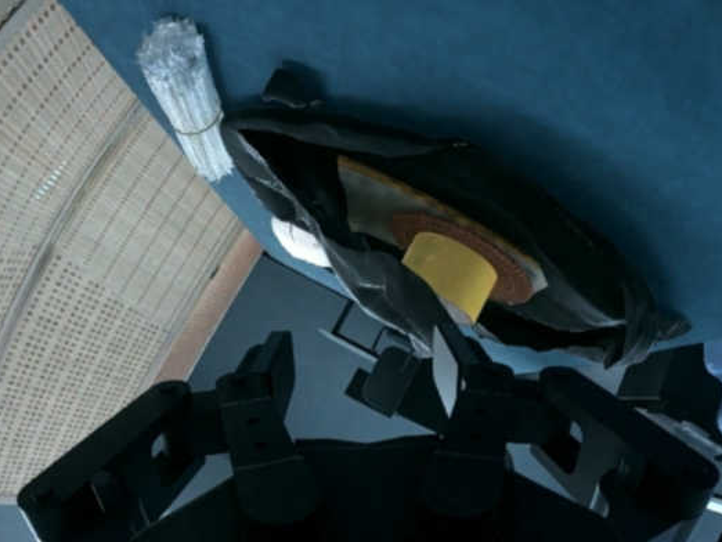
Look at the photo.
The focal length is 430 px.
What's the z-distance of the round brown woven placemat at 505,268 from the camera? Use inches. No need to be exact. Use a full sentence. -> The distance between the lens and the round brown woven placemat at 505,268 is 14 inches.
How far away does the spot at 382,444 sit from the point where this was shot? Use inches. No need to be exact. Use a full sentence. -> The camera sees the spot at 382,444 at a depth of 3 inches.
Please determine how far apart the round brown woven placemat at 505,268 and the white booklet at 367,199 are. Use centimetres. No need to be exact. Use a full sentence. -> Going straight from the round brown woven placemat at 505,268 to the white booklet at 367,199 covers 14 centimetres.
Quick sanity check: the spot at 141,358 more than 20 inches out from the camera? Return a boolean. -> true
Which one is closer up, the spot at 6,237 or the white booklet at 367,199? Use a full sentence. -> Comparing the spot at 6,237 and the white booklet at 367,199, the smaller distance from the camera belongs to the white booklet at 367,199.
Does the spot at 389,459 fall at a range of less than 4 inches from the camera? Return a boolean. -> true
